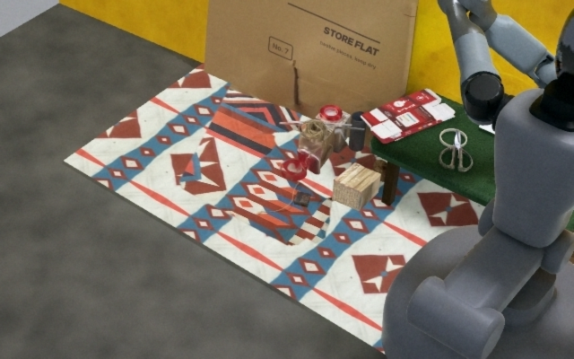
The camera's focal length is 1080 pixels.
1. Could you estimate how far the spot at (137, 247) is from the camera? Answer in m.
About 3.48 m.
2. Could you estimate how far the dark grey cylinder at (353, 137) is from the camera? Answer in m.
About 3.79 m.
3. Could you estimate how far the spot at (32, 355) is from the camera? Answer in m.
About 3.15 m.
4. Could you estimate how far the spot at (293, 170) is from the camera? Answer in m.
About 3.74 m.
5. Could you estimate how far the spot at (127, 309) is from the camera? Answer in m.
About 3.29 m.
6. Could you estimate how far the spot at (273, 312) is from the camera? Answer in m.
About 3.29 m.
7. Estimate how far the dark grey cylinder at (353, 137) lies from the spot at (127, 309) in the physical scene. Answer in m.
roughly 1.03 m
